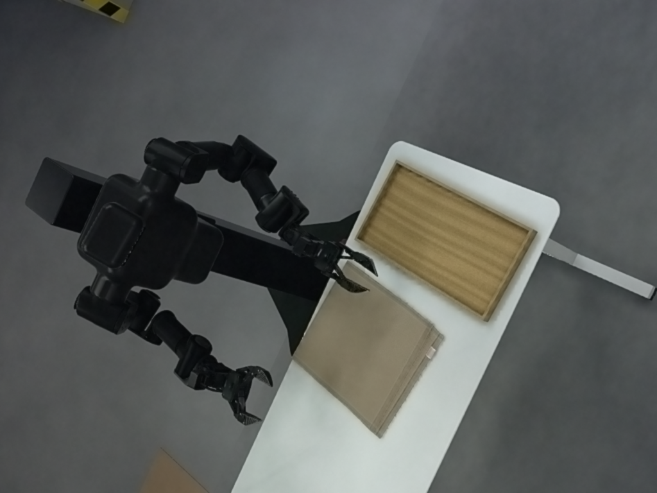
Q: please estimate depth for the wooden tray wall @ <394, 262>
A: 7.9 feet
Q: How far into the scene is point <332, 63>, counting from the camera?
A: 12.8 feet
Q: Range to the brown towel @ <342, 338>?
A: 8.2 feet
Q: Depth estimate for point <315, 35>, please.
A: 13.2 feet
